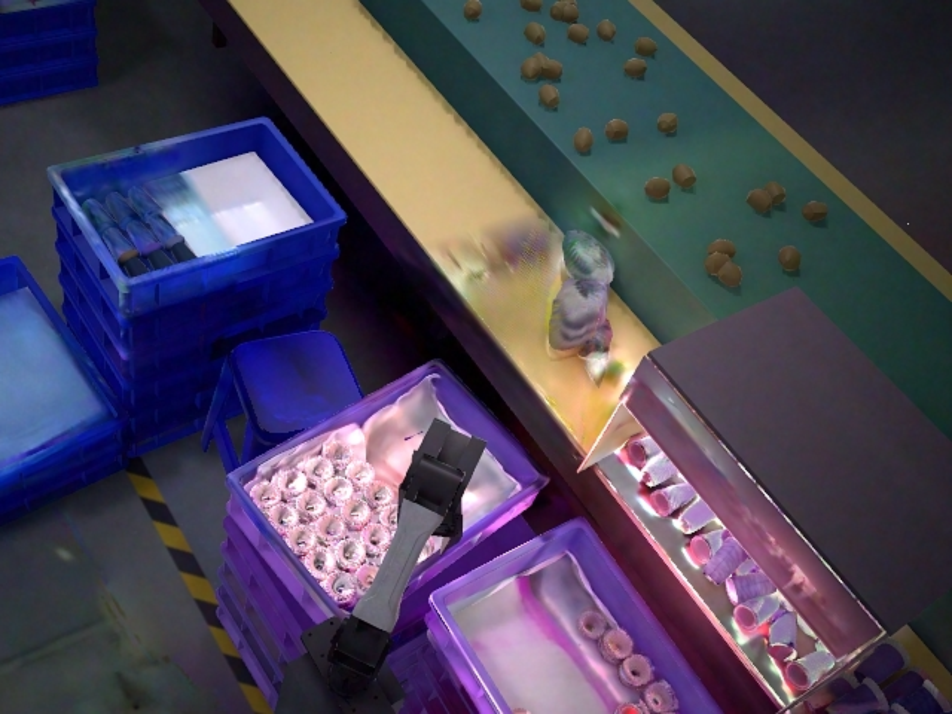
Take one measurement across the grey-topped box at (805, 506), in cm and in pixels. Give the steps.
Actual size ~ 56.3 cm
Endpoints: (668, 342), (904, 625)
Size in the image = sqrt((904 - 668)**2 + (625 - 342)**2) = 368 px
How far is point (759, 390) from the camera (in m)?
1.672
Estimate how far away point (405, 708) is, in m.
2.291
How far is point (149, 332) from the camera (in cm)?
222.8
